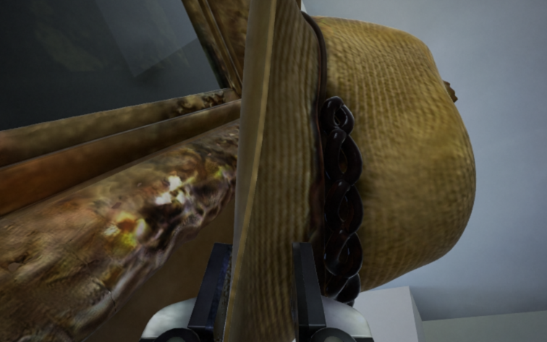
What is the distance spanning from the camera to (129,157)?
0.133 metres

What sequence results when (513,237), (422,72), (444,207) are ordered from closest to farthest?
1. (444,207)
2. (422,72)
3. (513,237)

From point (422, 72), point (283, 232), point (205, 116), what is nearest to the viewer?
point (283, 232)

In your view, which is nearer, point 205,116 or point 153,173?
point 153,173

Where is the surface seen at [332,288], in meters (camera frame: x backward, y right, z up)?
(-0.135, 0.027, -0.054)

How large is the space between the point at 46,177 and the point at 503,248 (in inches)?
57.83

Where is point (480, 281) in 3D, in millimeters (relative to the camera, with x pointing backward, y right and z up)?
(-1227, 868, -463)

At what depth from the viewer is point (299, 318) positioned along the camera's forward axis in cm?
7.8

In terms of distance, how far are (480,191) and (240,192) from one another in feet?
4.271

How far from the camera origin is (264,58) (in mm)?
62

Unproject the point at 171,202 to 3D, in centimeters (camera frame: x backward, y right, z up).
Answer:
(-11.4, -3.9, -1.2)

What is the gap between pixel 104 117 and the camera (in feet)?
0.421

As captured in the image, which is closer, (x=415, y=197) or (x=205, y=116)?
(x=415, y=197)

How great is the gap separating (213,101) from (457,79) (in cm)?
107.1

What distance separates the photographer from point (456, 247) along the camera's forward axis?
1.206 m

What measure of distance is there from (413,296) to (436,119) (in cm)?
145.1

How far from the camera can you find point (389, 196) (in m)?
0.135

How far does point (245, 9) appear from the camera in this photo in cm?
24.3

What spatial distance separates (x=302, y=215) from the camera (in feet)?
0.410

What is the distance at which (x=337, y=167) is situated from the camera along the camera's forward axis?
0.127 metres

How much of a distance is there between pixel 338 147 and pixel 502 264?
1428 millimetres

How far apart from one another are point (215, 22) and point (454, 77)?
103.1 centimetres

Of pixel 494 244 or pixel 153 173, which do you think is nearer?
pixel 153 173
